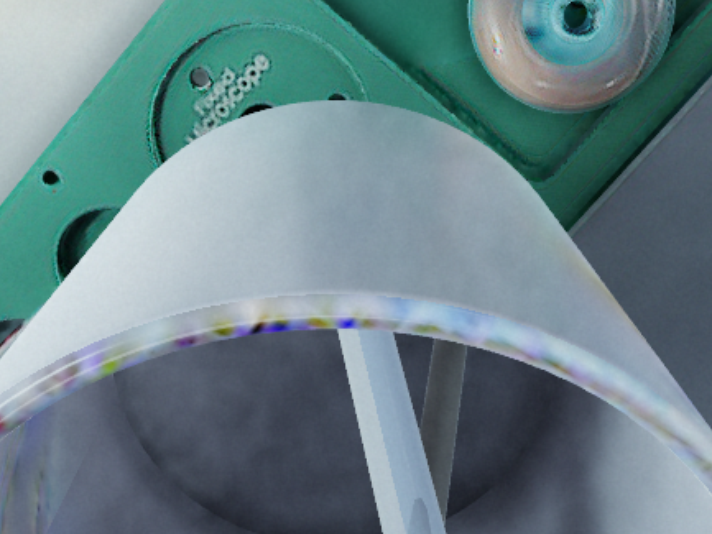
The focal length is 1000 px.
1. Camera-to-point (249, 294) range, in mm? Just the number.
75
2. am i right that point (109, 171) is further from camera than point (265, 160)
Yes.
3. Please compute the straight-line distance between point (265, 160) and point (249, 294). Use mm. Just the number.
45
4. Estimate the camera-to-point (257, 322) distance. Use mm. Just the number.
74
